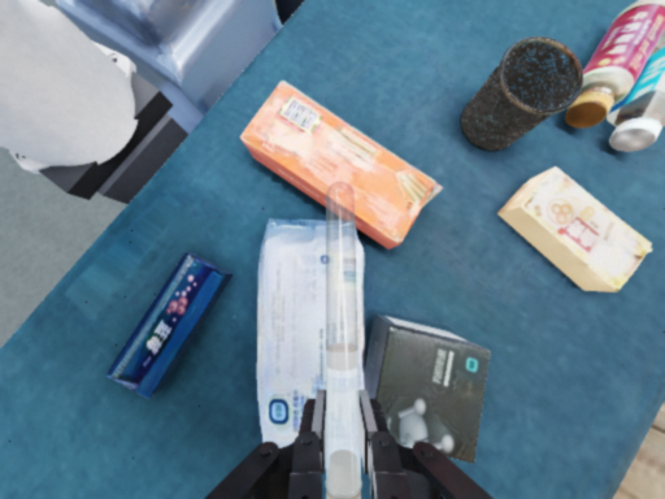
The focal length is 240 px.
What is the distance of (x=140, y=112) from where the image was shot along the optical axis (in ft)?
1.001

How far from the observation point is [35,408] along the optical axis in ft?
0.945

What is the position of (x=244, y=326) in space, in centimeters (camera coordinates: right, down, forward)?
(-11.1, 9.7, 30.2)

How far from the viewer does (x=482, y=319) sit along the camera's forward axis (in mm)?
308

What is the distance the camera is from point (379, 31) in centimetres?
35.0

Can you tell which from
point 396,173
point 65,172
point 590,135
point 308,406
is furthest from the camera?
point 590,135

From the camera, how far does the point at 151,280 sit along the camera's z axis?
30.7cm

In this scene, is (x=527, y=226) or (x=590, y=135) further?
(x=590, y=135)

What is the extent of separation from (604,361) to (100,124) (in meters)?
0.676

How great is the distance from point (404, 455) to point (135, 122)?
0.430 metres

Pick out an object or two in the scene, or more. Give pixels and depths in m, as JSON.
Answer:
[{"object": "dark blue long box", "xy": [199, 291], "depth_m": 0.283}, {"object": "orange box", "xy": [376, 178], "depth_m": 0.273}, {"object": "black mesh pen holder", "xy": [491, 126], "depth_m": 0.292}, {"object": "clear test tube", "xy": [347, 372], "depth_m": 0.139}, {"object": "yellow box", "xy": [608, 250], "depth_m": 0.281}]

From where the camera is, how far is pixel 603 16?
359 millimetres

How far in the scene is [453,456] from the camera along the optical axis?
21.7cm

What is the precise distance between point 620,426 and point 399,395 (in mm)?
314

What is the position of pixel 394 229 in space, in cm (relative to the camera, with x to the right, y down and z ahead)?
(6.9, -2.2, 26.7)

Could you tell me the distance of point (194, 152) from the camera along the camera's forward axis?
326 millimetres

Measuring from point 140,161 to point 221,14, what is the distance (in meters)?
0.292

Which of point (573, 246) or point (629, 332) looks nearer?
point (573, 246)
